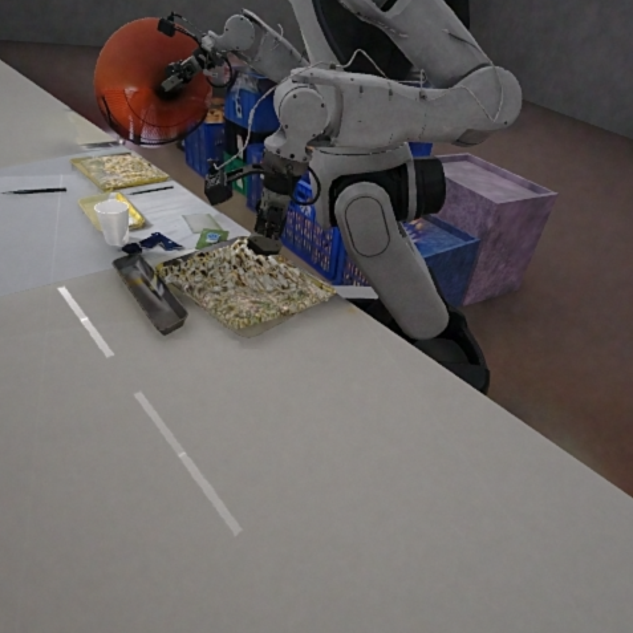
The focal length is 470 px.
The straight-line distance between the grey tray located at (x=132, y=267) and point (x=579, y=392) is 177 cm.
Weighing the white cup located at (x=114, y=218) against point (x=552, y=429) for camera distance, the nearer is the white cup located at (x=114, y=218).
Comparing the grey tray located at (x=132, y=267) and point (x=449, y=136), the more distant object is the grey tray located at (x=132, y=267).
